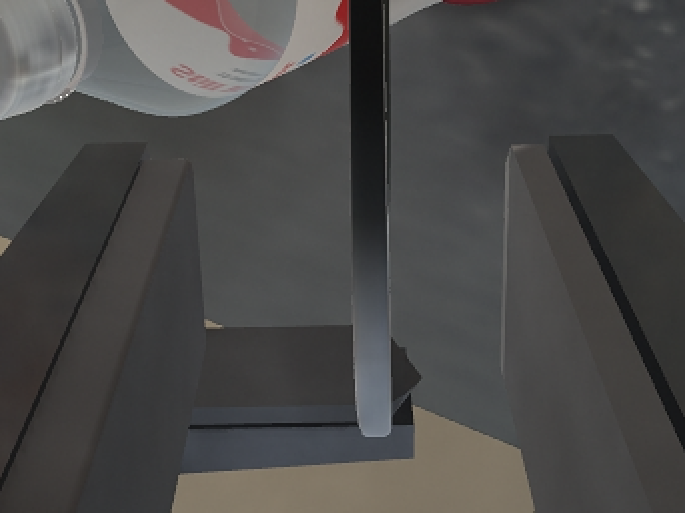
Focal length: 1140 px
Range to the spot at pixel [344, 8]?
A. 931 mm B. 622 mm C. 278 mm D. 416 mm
C.
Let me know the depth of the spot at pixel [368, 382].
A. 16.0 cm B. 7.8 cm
B.
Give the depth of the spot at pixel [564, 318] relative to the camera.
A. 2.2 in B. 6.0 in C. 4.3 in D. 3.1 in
A.
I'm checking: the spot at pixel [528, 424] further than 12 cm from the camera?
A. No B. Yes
A.
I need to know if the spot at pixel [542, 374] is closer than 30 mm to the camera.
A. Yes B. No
B.
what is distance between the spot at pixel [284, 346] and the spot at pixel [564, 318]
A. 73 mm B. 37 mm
A.
